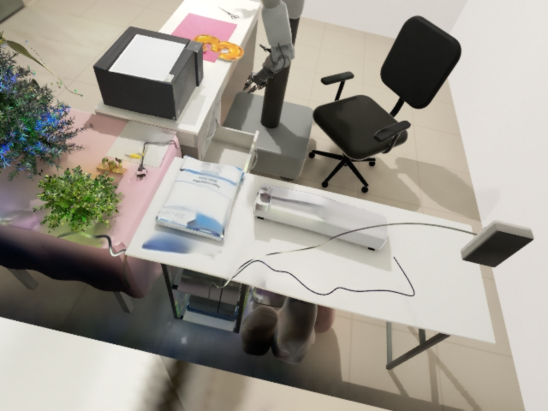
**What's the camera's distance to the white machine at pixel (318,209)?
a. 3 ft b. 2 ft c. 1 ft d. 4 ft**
d. 4 ft

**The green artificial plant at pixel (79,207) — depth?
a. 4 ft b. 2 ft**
a. 4 ft

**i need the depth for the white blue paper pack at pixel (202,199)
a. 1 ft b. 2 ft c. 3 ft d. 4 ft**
d. 4 ft

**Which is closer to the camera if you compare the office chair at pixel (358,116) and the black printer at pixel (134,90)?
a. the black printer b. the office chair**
a. the black printer

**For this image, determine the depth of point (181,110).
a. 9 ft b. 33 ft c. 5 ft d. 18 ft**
c. 5 ft

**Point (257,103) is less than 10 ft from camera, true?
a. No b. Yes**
b. Yes

